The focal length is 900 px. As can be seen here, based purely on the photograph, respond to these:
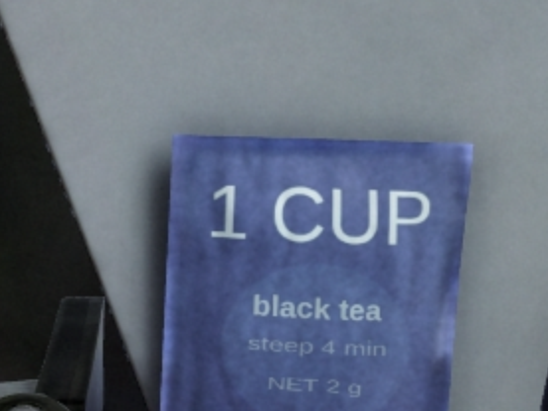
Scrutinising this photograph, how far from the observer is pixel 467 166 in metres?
0.202

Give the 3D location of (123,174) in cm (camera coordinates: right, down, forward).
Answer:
(-3.3, -0.7, 19.8)

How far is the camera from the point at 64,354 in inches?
5.19

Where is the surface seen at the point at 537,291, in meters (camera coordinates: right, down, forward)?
(0.058, 0.020, 0.212)

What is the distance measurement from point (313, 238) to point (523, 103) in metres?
0.054

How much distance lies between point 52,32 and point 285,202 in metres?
0.062

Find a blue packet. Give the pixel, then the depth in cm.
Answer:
(293, 301), 19.8 cm

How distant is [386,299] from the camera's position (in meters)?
0.201

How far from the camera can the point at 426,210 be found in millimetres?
201

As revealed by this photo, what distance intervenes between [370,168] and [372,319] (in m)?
0.033

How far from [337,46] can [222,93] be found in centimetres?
2.7

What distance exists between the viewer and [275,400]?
0.200 meters

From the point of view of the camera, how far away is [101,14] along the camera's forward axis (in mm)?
193

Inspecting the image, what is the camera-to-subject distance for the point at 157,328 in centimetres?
20.2

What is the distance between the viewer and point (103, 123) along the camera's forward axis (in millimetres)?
196
